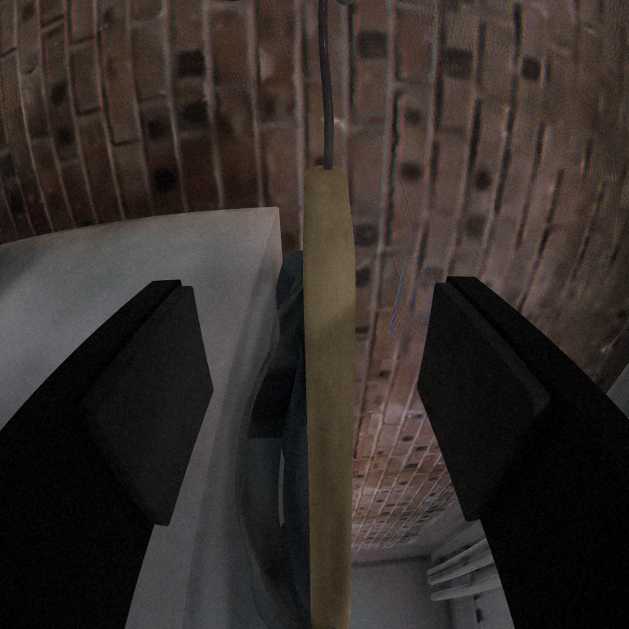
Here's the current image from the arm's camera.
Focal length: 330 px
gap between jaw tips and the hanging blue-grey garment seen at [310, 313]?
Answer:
1.3 cm
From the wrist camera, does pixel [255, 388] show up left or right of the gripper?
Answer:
Left
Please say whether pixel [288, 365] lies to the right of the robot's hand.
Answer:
No
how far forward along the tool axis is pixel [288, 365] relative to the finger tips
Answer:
14.2 cm
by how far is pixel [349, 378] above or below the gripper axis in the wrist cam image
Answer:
Down 1.7 cm
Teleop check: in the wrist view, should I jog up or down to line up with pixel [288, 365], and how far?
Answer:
Down 10.9 cm
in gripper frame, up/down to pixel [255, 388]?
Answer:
Down 8.9 cm
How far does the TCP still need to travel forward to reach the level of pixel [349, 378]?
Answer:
0.9 cm
